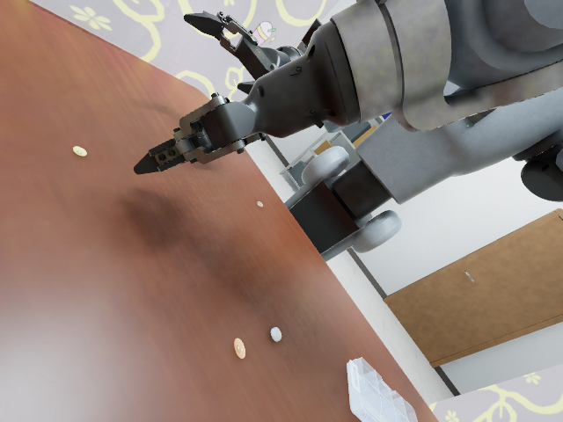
larger camera distance the clear plastic compartment box at x=373, y=396 or the point at x=87, y=237: The clear plastic compartment box at x=373, y=396
the point at x=245, y=229 depth: 0.378 metres
dist the point at x=436, y=77 to the clear plastic compartment box at x=373, y=396: 0.383 metres
camera range to the point at x=77, y=357: 0.148 metres
